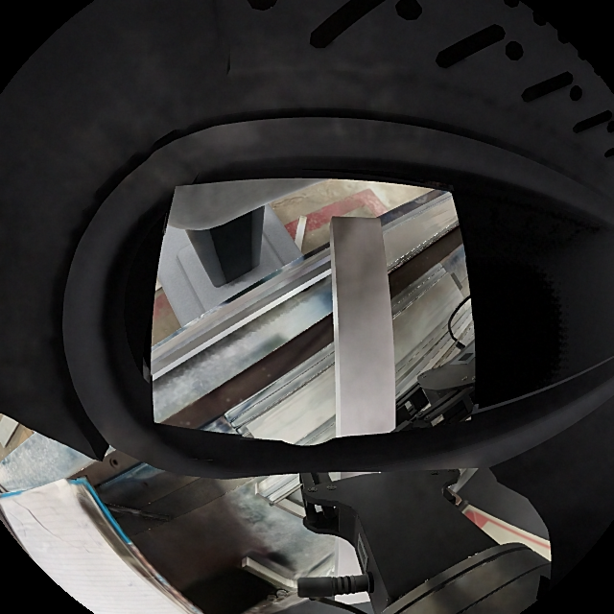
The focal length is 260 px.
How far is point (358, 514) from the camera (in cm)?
8.4
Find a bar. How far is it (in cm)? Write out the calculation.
Pixel: (364, 273)
Endpoints: (335, 326), (392, 324)
Span in the image = sqrt((392 - 335)^2 + (326 - 324)^2) = 57 px
Real span ≈ 4.0 cm
Distance = focal length * real span / span in the image = 260 * 4.0 / 57 = 18.2 cm
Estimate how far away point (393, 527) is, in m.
0.07
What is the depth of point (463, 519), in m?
0.06
